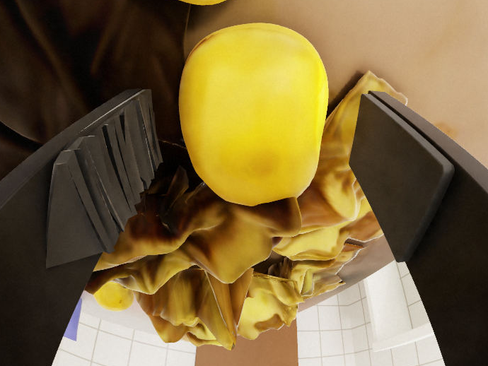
Is the breadth of the peeled yellow potato at (262, 104) smaller than 20 millimeters? (Y/N)

N

